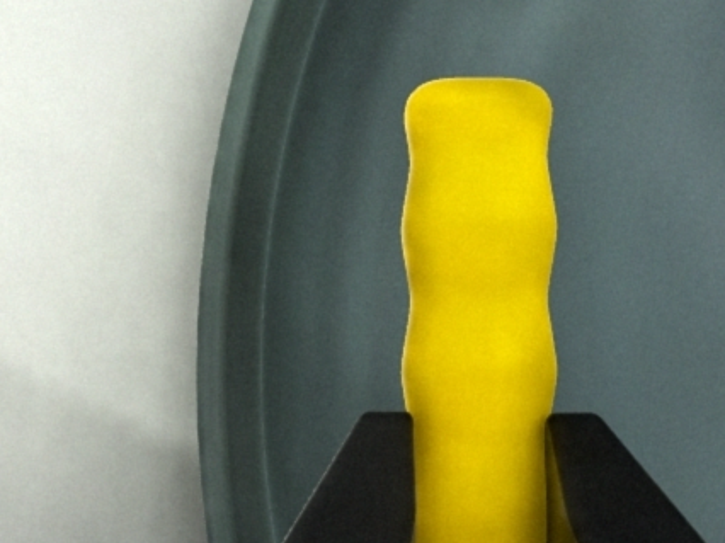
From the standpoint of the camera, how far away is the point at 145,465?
18.5cm

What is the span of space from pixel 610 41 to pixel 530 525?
8.8cm

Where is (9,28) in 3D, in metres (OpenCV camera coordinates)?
(-0.042, -0.029, 0.184)

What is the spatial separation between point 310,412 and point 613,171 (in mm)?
49

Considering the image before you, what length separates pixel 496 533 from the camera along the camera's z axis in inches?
4.69

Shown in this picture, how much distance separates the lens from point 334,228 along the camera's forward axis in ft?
0.588

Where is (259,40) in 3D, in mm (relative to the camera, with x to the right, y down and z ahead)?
(-10, -22, 151)

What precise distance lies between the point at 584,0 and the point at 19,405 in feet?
0.276

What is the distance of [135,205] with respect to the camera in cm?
18.6

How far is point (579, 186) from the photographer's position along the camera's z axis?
0.622 feet

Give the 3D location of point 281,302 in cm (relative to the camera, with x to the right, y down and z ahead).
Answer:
(-0.9, 0.3, 17.3)

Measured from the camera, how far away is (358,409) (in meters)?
0.181

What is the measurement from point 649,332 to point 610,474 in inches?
3.20

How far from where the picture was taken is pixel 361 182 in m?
0.181

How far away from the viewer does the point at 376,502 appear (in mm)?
108

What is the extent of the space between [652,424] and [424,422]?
0.251ft

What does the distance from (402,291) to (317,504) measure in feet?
0.254

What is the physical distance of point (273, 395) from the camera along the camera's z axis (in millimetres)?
172

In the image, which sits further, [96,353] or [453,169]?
[96,353]

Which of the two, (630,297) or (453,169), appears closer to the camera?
(453,169)
